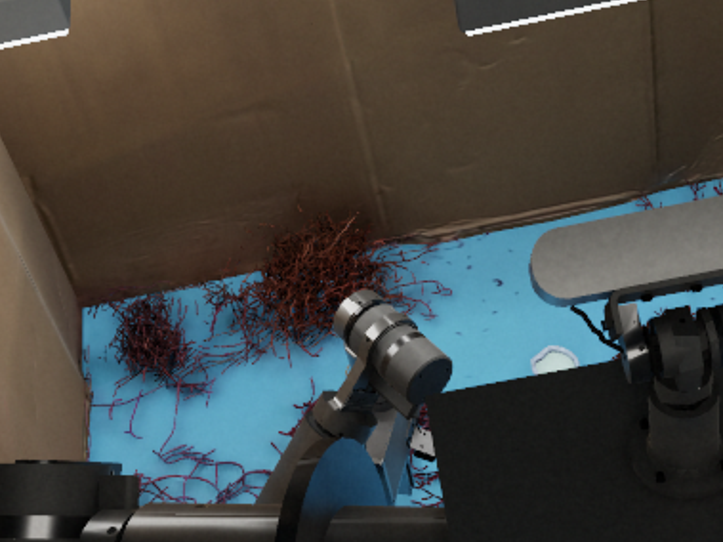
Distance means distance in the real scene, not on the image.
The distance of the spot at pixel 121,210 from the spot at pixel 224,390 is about 0.26 meters.
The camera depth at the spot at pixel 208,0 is 1.70 meters.
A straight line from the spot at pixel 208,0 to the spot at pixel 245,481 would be 0.57 meters long.
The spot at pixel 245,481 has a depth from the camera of 1.82 meters.
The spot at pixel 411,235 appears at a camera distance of 2.02 meters.
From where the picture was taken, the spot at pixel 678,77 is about 1.88 meters away.
